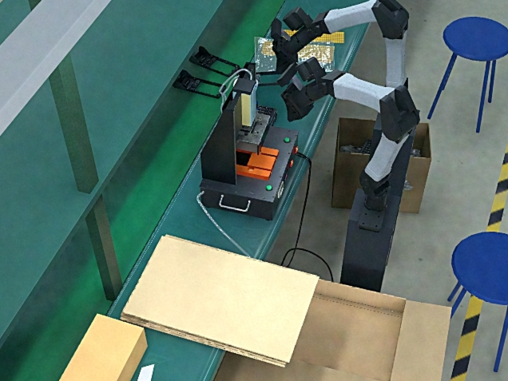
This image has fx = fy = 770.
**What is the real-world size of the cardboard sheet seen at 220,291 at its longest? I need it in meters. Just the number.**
0.48

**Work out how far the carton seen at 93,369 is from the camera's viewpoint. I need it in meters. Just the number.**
1.98

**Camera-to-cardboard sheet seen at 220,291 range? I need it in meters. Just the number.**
2.20

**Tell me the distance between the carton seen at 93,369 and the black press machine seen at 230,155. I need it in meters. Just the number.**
0.74

